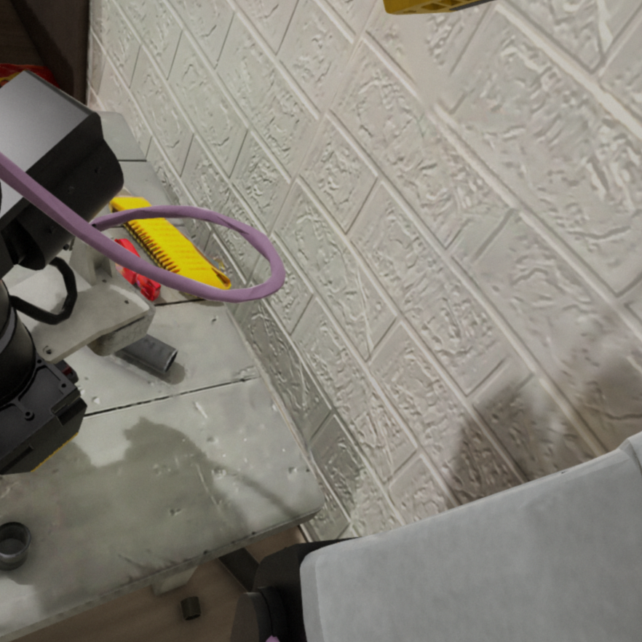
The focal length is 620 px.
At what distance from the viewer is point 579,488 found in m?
0.147

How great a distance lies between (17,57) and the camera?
4.044 feet

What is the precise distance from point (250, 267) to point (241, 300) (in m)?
0.570

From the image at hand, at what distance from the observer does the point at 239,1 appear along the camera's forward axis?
29.08 inches

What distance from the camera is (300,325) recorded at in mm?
742

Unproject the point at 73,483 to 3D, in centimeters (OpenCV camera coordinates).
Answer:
(-16.9, 11.1, 42.3)

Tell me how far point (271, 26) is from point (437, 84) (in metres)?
0.257

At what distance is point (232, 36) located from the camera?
2.492 feet

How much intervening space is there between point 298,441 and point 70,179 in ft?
1.816

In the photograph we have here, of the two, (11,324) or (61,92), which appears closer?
(61,92)

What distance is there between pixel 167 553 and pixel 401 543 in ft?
0.832

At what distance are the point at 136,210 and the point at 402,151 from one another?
1.002 feet

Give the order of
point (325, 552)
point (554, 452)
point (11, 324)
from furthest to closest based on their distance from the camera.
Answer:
point (554, 452)
point (11, 324)
point (325, 552)

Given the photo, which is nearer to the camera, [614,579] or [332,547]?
[614,579]

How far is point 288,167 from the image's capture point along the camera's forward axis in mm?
714

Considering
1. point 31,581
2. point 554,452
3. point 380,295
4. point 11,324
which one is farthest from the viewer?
point 380,295

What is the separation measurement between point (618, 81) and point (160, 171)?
0.706 meters

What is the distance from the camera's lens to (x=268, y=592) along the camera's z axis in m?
0.283

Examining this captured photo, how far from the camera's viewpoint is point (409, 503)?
0.644 meters

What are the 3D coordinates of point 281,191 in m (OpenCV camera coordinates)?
(-0.047, -0.151, 0.732)

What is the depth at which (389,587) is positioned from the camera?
219mm

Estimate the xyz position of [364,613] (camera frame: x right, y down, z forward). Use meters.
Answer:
(0.016, 0.108, 0.228)

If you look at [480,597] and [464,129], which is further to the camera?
[464,129]
